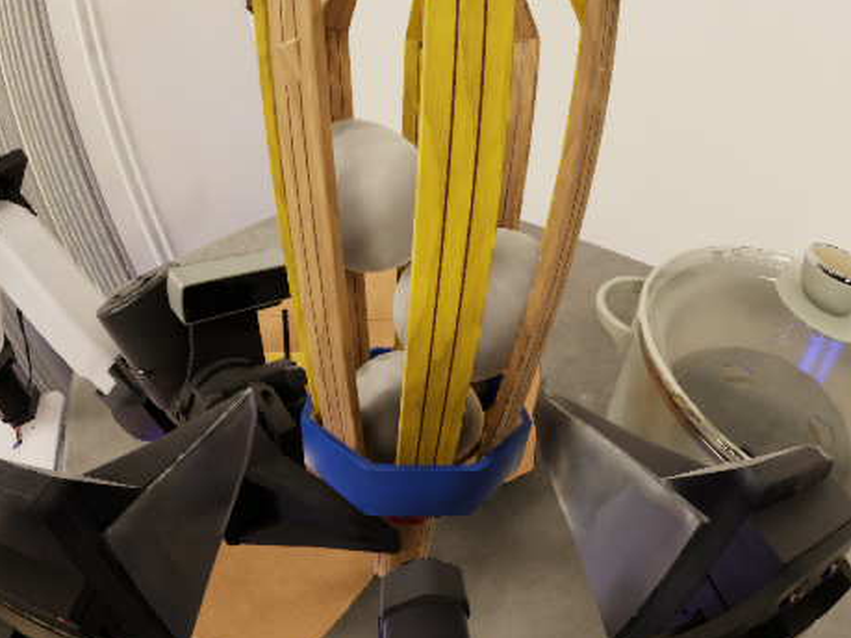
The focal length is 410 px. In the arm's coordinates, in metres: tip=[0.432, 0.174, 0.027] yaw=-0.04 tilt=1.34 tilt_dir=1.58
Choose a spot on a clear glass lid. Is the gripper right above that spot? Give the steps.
Clear glass lid: pixel (718, 357)
Where the gripper would land: (398, 423)
Offset right in the picture ≈ 0.149 m
Offset up in the picture ≈ 0.027 m
Picture right, in the arm's axes = (cos(yaw), sin(yaw)) = (cos(-0.04), sin(-0.04)) = (0.999, -0.040)
Picture up, in the arm's axes = (-sin(yaw), cos(yaw)) = (0.040, 0.999)
Move = offset right * picture right + offset up * picture up = 0.149 * (0.999, -0.040) + 0.027 * (0.040, 0.999) = (0.150, 0.021) m
New position = tip + move = (0.432, 0.174) + (0.150, 0.021) = (0.582, 0.195) m
Length of the move = sqrt(0.150^2 + 0.021^2) = 0.151 m
Lined up (within 0.02 m)? 0.151 >= 0.02, so no
